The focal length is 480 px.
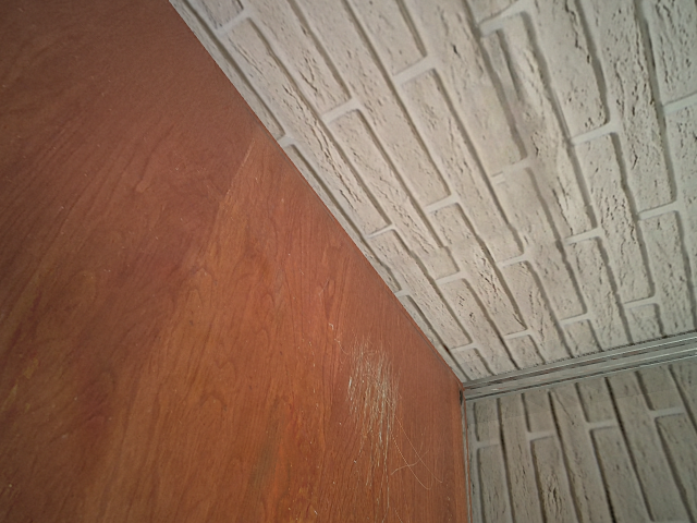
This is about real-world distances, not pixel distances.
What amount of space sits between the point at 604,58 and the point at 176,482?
530 millimetres

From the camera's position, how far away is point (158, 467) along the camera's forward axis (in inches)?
12.10

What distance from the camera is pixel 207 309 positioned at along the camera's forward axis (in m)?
0.389

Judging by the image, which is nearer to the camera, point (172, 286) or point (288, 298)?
point (172, 286)

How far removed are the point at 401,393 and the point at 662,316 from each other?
0.424 m

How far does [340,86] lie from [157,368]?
0.349m

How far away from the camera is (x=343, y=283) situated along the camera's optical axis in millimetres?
610

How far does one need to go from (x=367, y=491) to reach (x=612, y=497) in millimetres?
403

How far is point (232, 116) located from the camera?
51.0 centimetres

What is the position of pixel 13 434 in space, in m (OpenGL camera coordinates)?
(-0.169, -0.087, -0.244)

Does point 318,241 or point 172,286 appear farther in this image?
point 318,241

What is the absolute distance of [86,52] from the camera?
36.4 centimetres

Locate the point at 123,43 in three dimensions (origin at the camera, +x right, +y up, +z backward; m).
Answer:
(-0.188, 0.182, -0.402)

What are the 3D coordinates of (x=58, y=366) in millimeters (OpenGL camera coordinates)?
(-165, -60, -273)

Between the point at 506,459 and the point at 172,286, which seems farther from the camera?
the point at 506,459

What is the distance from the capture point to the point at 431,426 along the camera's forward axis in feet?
2.333

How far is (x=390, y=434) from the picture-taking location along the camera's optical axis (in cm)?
59.2

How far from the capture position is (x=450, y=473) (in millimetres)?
716

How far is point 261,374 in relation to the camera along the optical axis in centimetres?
42.1

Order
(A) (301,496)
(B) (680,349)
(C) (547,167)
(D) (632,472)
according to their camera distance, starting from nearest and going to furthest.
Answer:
1. (A) (301,496)
2. (C) (547,167)
3. (D) (632,472)
4. (B) (680,349)

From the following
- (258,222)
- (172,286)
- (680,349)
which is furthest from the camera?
(680,349)

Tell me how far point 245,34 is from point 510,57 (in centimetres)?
27.0

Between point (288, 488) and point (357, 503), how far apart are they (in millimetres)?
114
